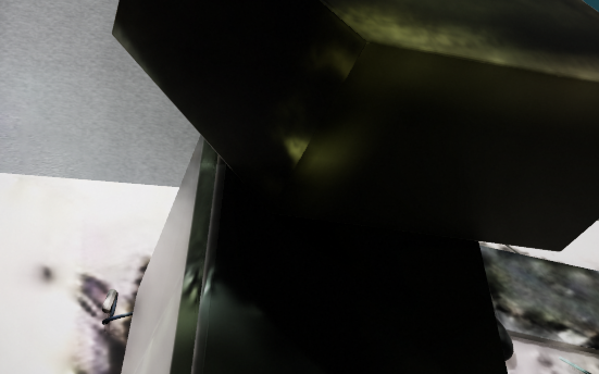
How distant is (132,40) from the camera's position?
1.887ft

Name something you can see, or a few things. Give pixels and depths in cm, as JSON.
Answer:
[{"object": "black box", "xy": [309, 97], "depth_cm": 46.0}]

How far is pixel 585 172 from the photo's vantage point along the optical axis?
542mm

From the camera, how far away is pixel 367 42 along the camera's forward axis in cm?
41.5

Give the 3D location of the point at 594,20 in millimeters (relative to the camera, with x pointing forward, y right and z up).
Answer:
(528, 197, 117)

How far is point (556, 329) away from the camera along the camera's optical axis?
3.665 ft

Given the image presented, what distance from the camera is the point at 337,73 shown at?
0.44 meters

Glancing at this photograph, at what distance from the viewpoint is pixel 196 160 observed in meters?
0.61

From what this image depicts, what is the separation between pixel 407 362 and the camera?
1.618ft

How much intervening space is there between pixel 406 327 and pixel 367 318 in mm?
28

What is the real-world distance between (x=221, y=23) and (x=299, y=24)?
0.246 feet

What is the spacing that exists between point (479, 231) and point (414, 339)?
119 mm

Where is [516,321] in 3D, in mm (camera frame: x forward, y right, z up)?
(1098, 299, -190)

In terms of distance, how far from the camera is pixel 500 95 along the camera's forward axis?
466mm
